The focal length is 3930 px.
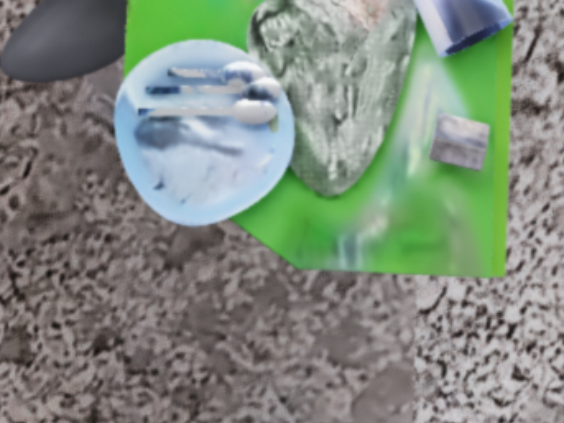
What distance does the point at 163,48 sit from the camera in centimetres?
449.2

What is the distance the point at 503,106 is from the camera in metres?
4.536

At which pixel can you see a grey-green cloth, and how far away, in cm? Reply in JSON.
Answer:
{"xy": [324, 58], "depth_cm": 449.8}

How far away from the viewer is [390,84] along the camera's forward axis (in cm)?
450.9

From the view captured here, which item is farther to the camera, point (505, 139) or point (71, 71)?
point (71, 71)

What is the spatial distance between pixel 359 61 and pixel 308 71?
6.0 centimetres

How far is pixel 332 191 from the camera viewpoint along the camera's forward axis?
4.507 m

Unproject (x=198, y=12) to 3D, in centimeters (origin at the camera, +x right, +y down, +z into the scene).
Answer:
(-9.7, -22.9, 453.0)

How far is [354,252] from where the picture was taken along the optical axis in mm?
4515

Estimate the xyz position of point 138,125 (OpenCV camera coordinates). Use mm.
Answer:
(-164, -98, 4508)

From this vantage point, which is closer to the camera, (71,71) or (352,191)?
(352,191)

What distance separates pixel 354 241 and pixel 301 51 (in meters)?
0.226

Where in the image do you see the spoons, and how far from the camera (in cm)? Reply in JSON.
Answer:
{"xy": [258, 106], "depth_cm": 449.1}

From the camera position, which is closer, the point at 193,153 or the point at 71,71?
the point at 193,153

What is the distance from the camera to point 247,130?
4.517 metres

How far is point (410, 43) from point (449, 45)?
8.0cm

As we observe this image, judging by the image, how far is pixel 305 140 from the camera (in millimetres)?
4495

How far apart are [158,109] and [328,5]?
0.228 metres

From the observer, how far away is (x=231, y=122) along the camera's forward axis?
14.820ft
